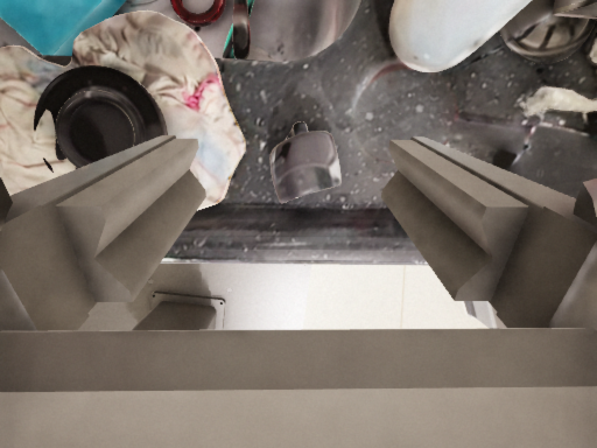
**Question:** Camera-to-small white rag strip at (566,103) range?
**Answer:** 19.3 centimetres

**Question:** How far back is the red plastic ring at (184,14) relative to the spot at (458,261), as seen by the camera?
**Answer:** 23.7 centimetres

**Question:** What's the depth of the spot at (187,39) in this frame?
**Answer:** 17.5 centimetres

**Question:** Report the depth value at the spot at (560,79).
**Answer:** 19.7 centimetres

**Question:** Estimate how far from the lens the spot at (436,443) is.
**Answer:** 1.6 centimetres

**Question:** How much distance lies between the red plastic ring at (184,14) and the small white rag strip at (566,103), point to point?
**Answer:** 34.2 centimetres

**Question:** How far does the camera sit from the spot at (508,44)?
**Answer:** 19.0 centimetres

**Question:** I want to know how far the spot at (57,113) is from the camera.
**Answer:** 17.9 centimetres

